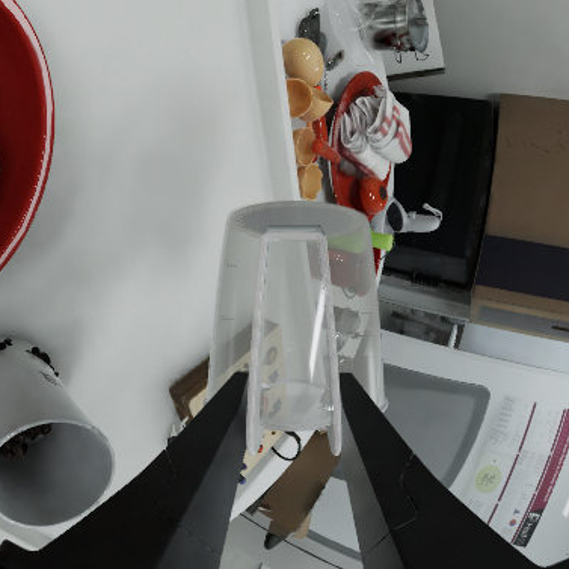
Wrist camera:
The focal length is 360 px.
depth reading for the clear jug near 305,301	93 mm.
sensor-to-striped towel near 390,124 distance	452 mm.
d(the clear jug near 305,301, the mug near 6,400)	161 mm.
